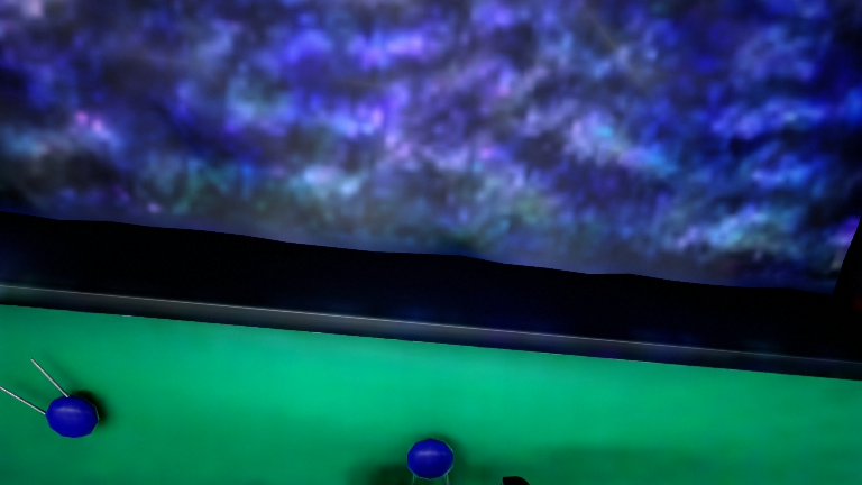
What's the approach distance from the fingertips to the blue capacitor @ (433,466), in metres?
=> 0.005 metres
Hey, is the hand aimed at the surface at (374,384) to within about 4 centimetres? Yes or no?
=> yes
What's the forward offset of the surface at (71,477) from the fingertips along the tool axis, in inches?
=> 0.3 inches
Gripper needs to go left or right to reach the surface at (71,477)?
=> left
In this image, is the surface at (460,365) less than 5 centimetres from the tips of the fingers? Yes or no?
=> yes
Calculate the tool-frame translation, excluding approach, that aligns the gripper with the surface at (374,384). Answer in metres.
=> 0.006 metres left / 0.017 metres up
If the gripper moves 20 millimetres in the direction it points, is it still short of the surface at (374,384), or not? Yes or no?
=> no
